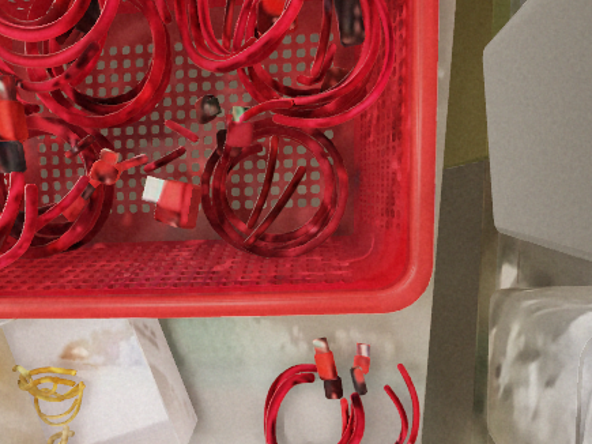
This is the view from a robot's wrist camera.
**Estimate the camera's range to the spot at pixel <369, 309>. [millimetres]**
186

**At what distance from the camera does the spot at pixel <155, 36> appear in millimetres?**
212

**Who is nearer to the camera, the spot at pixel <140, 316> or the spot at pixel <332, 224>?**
spot at pixel <140, 316>

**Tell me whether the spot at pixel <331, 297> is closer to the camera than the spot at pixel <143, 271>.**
yes

